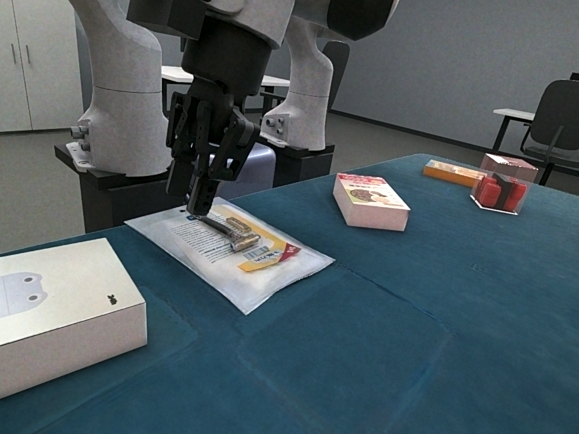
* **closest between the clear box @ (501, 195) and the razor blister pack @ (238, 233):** the razor blister pack
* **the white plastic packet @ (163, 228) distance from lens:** 50 centimeters
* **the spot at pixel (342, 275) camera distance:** 47 centimeters
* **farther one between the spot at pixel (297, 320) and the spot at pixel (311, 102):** the spot at pixel (311, 102)
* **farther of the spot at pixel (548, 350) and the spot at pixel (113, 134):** the spot at pixel (113, 134)
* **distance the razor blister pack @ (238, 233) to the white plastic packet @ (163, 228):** 11 centimeters
